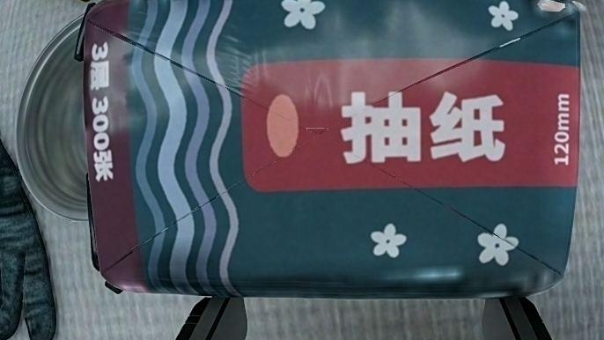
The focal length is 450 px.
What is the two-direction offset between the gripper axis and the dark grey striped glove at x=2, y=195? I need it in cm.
left 26.1 cm; up 0.4 cm
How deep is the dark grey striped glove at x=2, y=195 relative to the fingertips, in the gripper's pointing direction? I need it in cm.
10.5 cm
